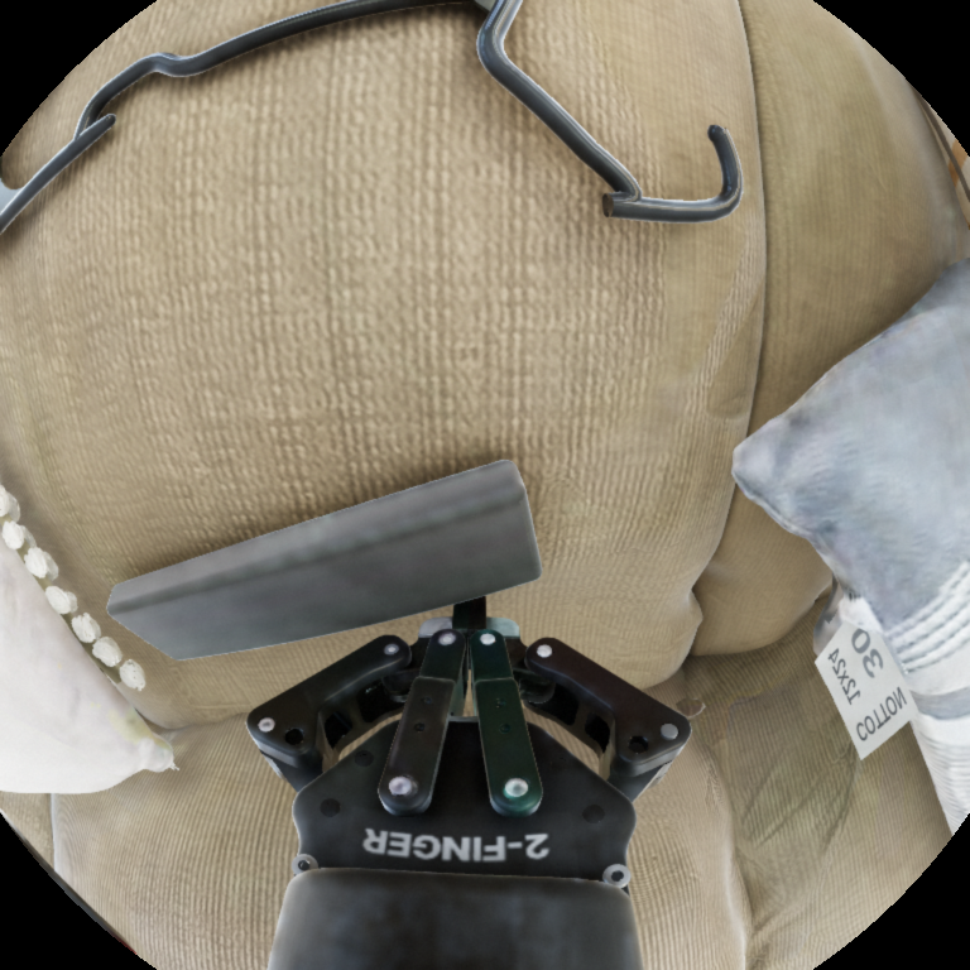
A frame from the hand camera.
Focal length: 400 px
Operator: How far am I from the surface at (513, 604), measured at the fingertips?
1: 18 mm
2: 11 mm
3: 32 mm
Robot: 3: 32 mm
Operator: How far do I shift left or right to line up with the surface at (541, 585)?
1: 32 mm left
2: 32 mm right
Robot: 2: 32 mm right
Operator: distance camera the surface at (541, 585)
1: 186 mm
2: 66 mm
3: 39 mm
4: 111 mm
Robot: 1: 186 mm
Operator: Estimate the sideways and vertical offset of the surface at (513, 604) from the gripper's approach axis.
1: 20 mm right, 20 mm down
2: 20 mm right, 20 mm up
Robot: 1: 20 mm right, 20 mm down
